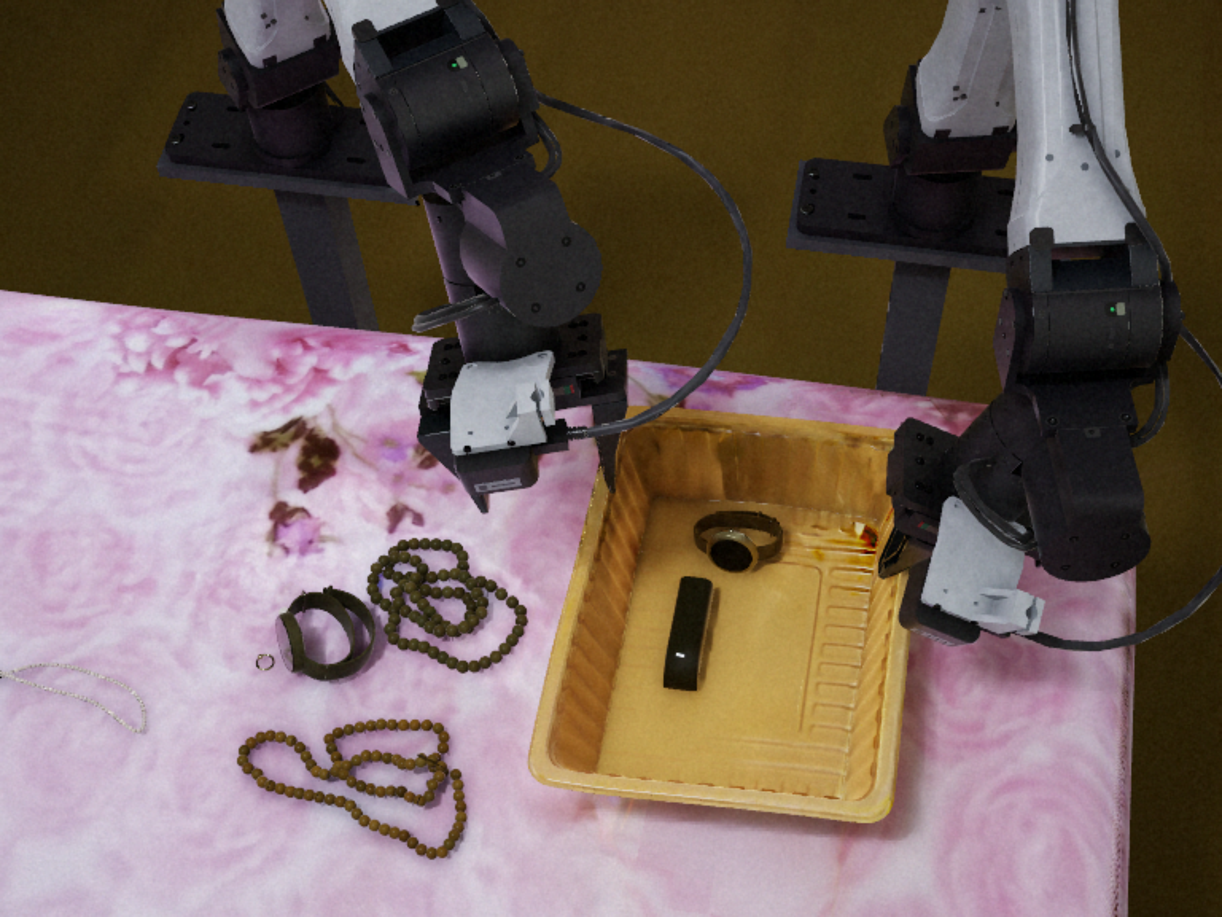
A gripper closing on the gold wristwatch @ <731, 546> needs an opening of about 0.043 metres.
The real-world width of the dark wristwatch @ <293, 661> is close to 0.063 metres.
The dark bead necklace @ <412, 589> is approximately 0.068 metres in width.
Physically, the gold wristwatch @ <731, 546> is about 0.060 metres in length.
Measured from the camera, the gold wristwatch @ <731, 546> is 1.151 metres away.
